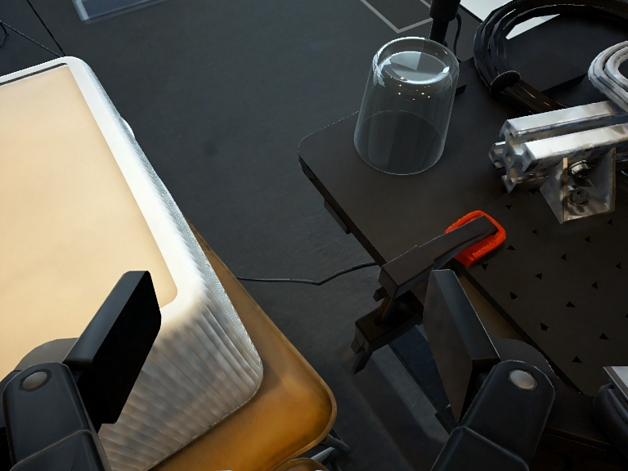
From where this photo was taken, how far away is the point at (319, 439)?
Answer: Around 0.308 m.
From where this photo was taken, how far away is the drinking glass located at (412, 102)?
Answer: Around 0.274 m.
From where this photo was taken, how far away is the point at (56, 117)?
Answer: Around 0.288 m.
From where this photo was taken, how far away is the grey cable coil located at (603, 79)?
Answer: Around 0.301 m.
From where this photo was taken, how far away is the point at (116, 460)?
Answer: Around 0.259 m.
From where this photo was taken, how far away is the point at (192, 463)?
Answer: Around 0.299 m.
